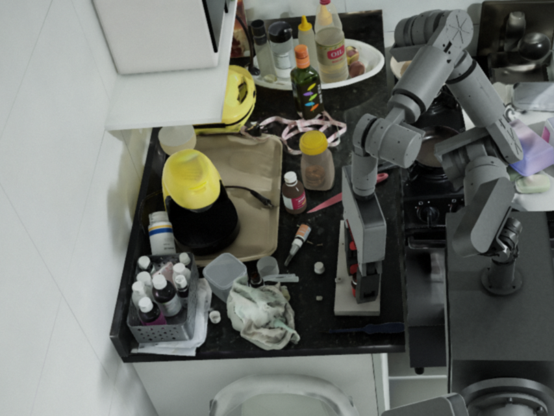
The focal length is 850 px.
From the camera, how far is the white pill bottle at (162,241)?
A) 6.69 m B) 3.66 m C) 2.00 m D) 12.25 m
C
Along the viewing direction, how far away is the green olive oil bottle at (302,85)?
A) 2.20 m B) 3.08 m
A
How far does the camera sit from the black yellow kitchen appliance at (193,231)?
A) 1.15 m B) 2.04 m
B
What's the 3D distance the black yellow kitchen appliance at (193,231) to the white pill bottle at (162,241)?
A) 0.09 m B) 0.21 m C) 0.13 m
A
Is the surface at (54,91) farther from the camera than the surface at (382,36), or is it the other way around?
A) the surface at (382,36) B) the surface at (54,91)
A
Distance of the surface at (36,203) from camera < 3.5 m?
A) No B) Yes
B
